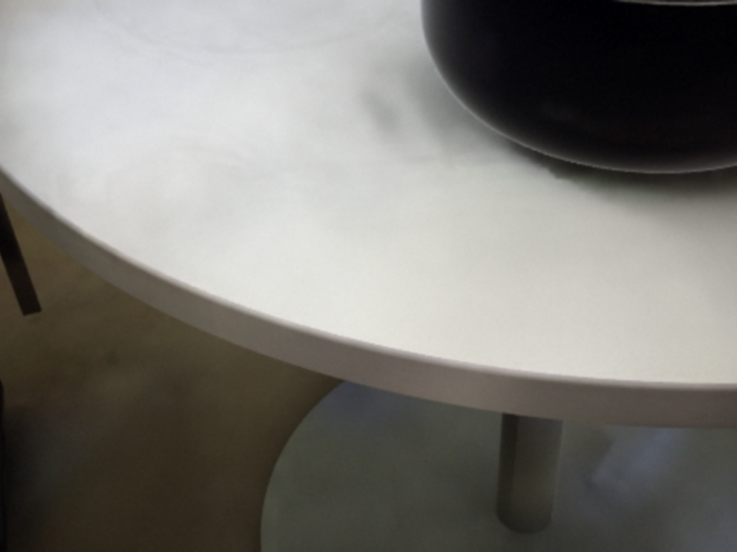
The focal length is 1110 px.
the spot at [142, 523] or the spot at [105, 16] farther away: The spot at [142, 523]
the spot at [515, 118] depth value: 22 inches
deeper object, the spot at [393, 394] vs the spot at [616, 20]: The spot at [393, 394]
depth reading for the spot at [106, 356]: 59 inches
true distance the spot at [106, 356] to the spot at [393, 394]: 16 inches
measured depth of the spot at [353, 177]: 22 inches
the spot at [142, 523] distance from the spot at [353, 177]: 33 inches
